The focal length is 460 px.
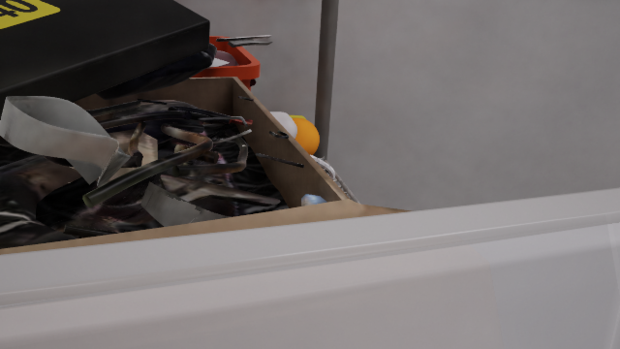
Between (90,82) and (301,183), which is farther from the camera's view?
(301,183)

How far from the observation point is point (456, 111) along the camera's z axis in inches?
34.93

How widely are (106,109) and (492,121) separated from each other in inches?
32.51

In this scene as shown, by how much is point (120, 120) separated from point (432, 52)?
0.67 meters

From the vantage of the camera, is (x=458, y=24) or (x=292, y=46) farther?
(x=458, y=24)

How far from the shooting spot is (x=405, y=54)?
2.663 ft

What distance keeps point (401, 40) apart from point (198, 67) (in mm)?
582

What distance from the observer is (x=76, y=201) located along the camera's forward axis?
11.01 inches

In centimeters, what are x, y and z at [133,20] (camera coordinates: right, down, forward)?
(-10.2, -8.9, 26.8)

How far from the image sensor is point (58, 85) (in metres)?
0.22

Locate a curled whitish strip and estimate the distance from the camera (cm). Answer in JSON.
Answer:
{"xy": [80, 145], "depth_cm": 16.1}

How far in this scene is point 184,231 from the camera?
7.09 inches

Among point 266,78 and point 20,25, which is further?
point 266,78

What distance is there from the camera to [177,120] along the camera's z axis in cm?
33.8

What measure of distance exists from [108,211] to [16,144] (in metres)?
0.12

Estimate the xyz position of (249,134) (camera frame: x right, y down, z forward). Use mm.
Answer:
(-49, -32, 372)

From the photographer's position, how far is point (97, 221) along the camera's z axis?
265 millimetres

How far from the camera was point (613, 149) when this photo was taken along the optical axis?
3.365 ft
